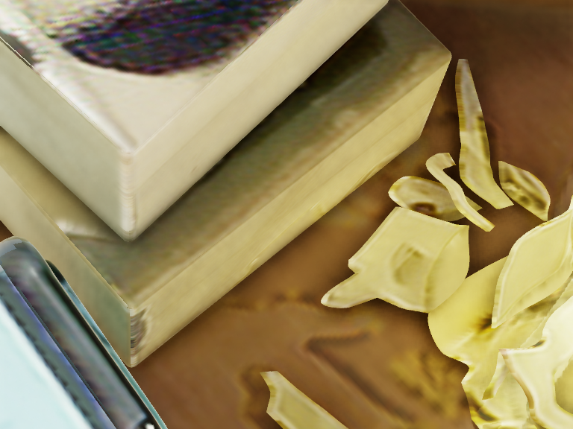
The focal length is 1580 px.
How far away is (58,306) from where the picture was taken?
0.356 m

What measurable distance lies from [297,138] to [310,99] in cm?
1.2

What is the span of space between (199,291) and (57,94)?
0.306ft

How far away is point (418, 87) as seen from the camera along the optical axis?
42.6cm

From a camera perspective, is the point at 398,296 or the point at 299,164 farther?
the point at 398,296

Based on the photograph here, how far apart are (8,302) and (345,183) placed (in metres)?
0.129

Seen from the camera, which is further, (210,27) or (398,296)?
(398,296)

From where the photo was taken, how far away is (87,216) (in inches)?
15.78

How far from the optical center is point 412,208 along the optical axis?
461 millimetres

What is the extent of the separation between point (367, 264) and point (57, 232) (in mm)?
87

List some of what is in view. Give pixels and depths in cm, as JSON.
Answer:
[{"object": "beige block", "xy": [312, 138], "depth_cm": 41.4}]

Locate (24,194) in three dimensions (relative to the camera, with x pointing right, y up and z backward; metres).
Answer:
(-0.067, 0.005, -0.404)

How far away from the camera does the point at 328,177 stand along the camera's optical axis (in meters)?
0.432

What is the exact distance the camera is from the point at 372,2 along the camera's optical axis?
1.371 feet

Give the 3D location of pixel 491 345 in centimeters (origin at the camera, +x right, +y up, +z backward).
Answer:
(5.8, -3.7, -44.6)

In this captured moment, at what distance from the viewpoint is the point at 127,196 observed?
0.370 m

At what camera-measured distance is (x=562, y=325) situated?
1.404 feet

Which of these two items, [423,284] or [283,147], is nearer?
[283,147]
